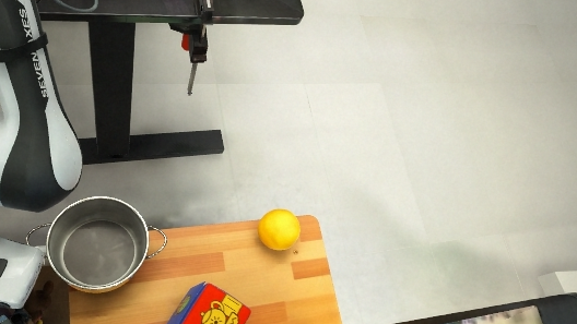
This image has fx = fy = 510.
Input: The plush cube near 219,323 nearer to the lens than the surface at 530,239?
Output: yes
Input: The surface at 349,287 nearer to the lens than the silver pot near 112,236?
Output: no
Input: The surface at 342,24 nearer to the lens than the yellow fruit near 272,234?
Output: no
Input: The surface at 177,59 nearer to the lens than the surface at 48,277?
Output: no
Input: The surface at 484,246 nearer to the lens than the surface at 222,287?
Output: no
Input: So how far is the surface at 349,287 from the surface at 222,287? Reply in plain English.
Output: Roughly 76.1cm in a straight line.
